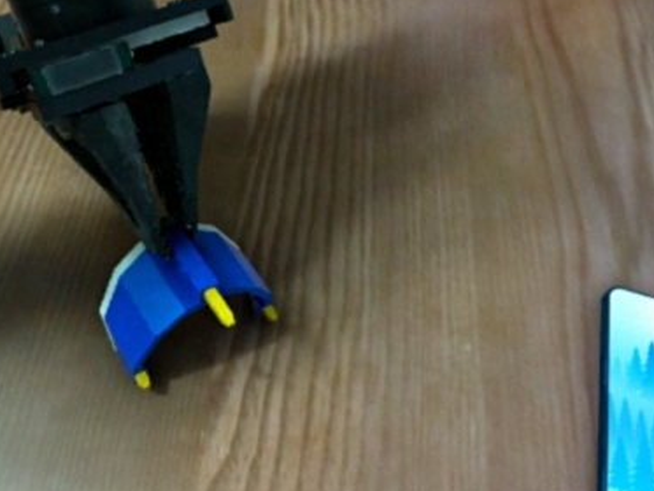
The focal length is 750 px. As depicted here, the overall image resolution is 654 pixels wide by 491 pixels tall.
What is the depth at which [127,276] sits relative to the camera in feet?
1.143

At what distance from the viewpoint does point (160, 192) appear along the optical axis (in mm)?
352

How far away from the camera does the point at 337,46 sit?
0.519 metres

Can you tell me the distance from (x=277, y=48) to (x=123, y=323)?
241 millimetres

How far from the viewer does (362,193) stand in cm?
45.3

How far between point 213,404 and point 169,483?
1.69 inches

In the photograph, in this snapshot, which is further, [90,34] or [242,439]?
[242,439]

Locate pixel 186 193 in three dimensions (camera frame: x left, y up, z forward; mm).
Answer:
(62, 23, 329)

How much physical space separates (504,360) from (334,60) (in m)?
0.233

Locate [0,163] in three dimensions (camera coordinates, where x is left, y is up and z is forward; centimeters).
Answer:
(18.3, 4.6, 41.3)

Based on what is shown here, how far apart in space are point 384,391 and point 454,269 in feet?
0.300

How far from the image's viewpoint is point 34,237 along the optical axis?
0.393 metres

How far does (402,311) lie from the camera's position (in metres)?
0.415

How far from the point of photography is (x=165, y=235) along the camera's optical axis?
1.082ft

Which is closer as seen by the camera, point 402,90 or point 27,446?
point 27,446

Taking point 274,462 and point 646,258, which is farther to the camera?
point 646,258

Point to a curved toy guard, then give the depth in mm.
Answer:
(167, 286), 340 mm

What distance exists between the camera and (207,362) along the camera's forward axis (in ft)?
1.233
